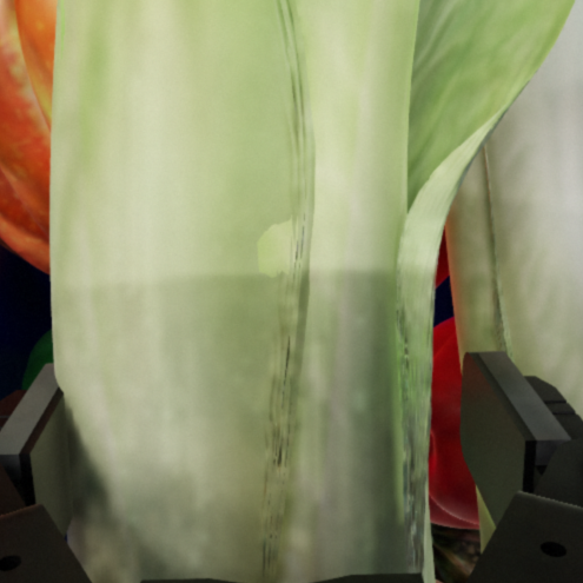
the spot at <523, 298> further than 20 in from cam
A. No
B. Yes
A.
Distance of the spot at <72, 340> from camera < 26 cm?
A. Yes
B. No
A.
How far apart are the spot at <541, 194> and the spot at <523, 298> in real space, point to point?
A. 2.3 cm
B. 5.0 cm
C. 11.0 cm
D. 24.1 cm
A.
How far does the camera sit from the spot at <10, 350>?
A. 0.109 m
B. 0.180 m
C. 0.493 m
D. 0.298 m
D.
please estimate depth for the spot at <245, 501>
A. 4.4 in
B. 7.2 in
A.
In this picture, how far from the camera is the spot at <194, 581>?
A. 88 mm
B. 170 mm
A.
